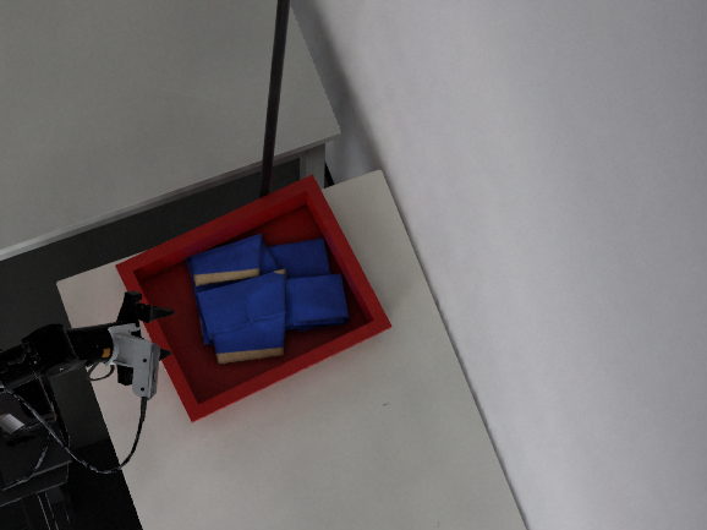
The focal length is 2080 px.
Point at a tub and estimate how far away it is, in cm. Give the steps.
Position in the image: (188, 359)
Endpoints: (216, 218), (291, 375)
Span in the image = √((291 - 216)² + (375 - 218)²) = 174 px
Actual span ≈ 29.6 cm
Distance = focal length · actual span / span in the image = 2080 · 29.6 / 174 = 353.8 cm
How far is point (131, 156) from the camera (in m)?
3.560
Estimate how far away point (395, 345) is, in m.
3.494
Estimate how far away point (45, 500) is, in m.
3.457
